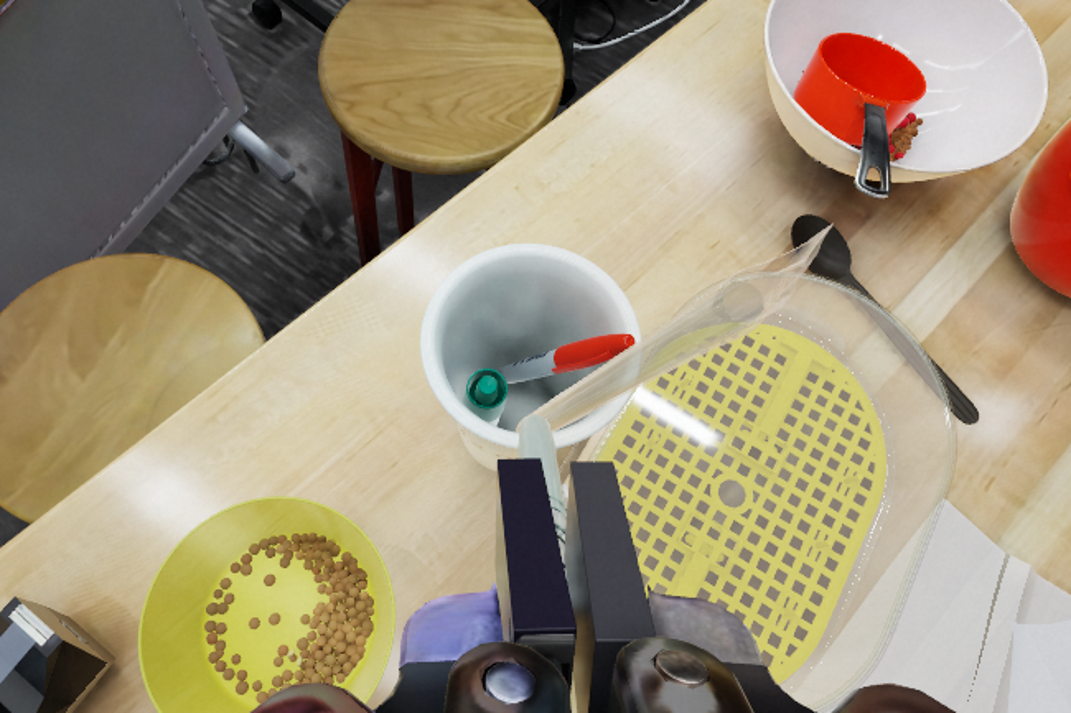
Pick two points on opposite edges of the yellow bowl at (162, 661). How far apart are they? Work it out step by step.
Actual size ≈ 12.0 cm
Opposite edges: (138, 649), (390, 578)
Size in the image = √((390 − 138)² + (649 − 578)²) = 262 px
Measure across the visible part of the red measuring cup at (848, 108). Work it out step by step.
Actual size ≈ 6.8 cm
Opposite edges: (794, 89), (897, 126)
Size in the image = √((897 − 794)² + (126 − 89)²) = 109 px
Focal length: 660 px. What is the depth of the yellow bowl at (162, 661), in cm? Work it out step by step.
Depth = focal length × actual size / size in the image = 660 × 12.0 / 262 = 30.2 cm
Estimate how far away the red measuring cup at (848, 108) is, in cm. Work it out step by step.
Depth = focal length × actual size / size in the image = 660 × 6.8 / 109 = 41.2 cm
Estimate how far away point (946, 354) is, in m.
0.42
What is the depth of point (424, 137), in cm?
83.1
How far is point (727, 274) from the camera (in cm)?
43.5
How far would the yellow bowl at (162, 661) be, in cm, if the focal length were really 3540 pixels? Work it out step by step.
Depth = focal length × actual size / size in the image = 3540 × 12.0 / 262 = 162.1 cm
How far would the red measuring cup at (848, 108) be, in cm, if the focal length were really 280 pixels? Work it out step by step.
Depth = focal length × actual size / size in the image = 280 × 6.8 / 109 = 17.5 cm
